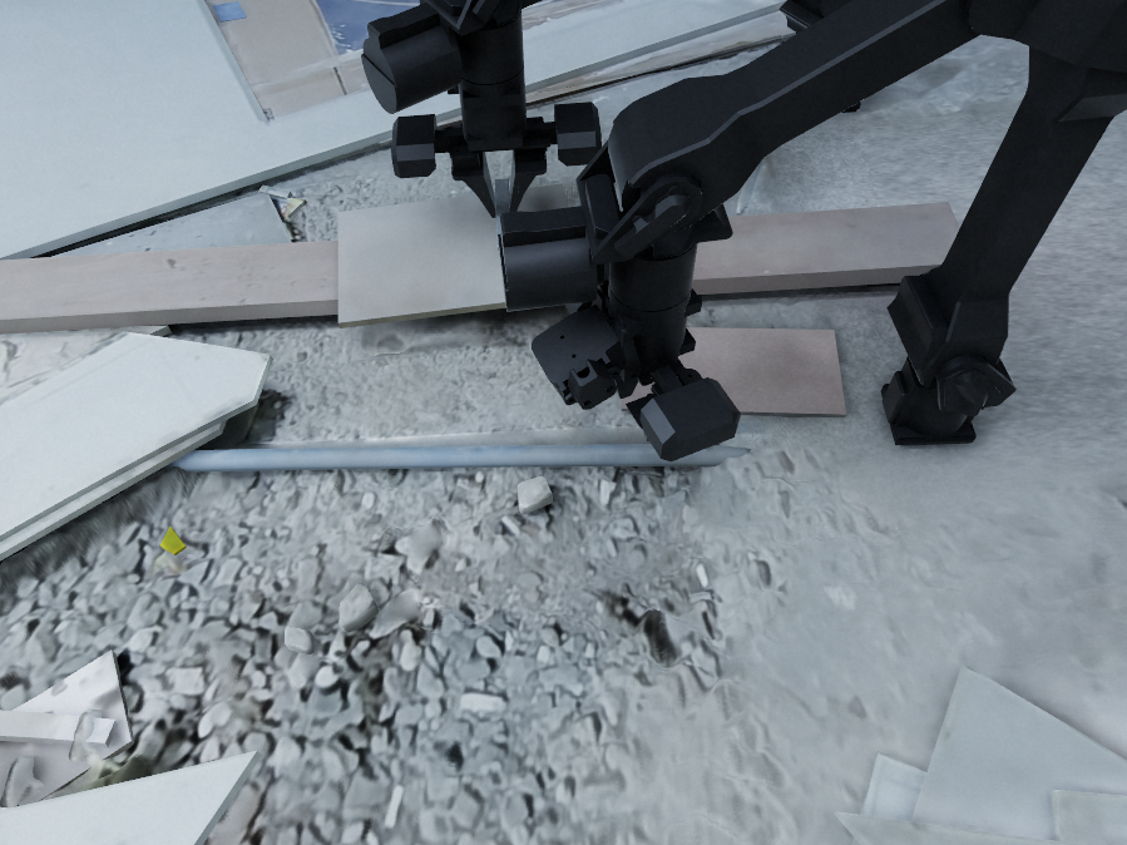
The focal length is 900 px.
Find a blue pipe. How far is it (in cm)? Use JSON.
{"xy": [587, 455], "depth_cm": 78.3}
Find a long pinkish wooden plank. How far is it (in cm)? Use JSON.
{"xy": [85, 297], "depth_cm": 90.1}
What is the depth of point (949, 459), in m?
0.766
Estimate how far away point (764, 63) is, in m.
0.503
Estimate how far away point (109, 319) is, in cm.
89.2
